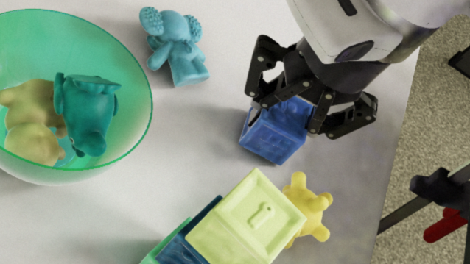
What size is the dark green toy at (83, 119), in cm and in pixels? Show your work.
Real size ≈ 7.2 cm
Edges: (80, 157), (88, 75)
Size in the image = √((88 − 80)² + (157 − 75)²) = 82 px
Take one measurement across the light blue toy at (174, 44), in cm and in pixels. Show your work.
Real size ≈ 8.1 cm
Edges: (168, 9), (181, 86)
Size in the image = √((181 − 168)² + (86 − 9)²) = 78 px
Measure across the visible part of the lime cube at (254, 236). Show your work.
Real size ≈ 5.4 cm
Edges: (219, 201), (275, 257)
Size in the image = √((275 − 219)² + (257 − 201)²) = 79 px
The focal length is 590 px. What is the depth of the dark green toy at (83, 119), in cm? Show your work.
Distance = focal length × real size ÷ size in the image = 590 × 7.2 ÷ 82 = 51.8 cm
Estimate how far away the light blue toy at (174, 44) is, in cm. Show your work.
Distance = focal length × real size ÷ size in the image = 590 × 8.1 ÷ 78 = 61.3 cm
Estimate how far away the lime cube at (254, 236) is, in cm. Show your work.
Distance = focal length × real size ÷ size in the image = 590 × 5.4 ÷ 79 = 40.3 cm
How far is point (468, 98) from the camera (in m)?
2.032
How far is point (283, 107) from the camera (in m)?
0.615
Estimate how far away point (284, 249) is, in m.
0.609
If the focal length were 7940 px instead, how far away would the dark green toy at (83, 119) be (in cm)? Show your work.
Distance = focal length × real size ÷ size in the image = 7940 × 7.2 ÷ 82 = 697.2 cm
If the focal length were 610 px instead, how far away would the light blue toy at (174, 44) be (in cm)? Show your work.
Distance = focal length × real size ÷ size in the image = 610 × 8.1 ÷ 78 = 63.3 cm
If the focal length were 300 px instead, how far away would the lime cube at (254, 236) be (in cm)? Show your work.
Distance = focal length × real size ÷ size in the image = 300 × 5.4 ÷ 79 = 20.5 cm
